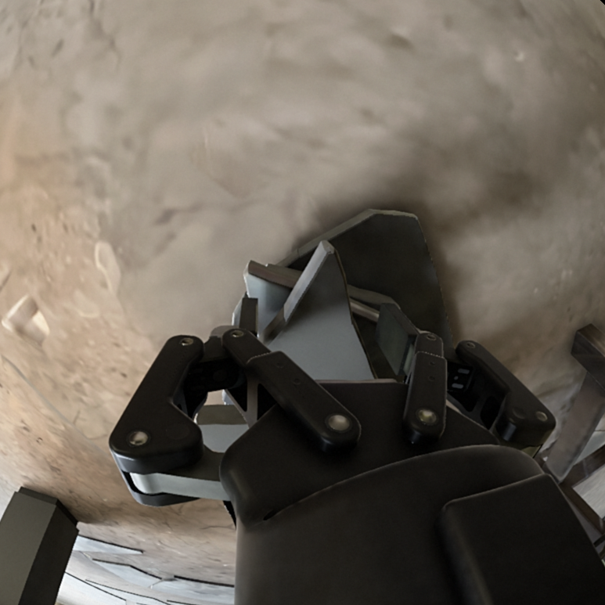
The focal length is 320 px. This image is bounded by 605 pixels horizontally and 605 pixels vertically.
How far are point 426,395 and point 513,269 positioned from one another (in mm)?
230

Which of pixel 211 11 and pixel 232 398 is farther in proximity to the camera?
pixel 211 11

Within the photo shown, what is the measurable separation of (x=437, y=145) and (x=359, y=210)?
0.078 metres

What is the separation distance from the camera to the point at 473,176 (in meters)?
0.209

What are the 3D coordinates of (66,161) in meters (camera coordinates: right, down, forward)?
(-0.170, -0.109, 0.175)

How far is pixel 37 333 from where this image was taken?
235 millimetres

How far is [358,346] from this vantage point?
16.3 centimetres

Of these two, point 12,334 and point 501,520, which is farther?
point 12,334

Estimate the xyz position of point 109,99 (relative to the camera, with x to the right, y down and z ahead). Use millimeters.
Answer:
(-127, -144, 161)

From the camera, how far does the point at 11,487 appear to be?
0.385 meters

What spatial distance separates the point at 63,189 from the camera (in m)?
0.184

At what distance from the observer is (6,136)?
15.3 centimetres

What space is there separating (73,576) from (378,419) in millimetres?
1678

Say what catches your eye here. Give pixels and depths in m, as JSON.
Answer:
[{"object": "grey slab", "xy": [138, 578], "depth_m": 0.619}]

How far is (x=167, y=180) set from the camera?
0.638ft

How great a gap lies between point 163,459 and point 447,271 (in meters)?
0.242

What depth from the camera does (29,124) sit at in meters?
0.154

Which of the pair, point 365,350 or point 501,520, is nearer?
point 501,520
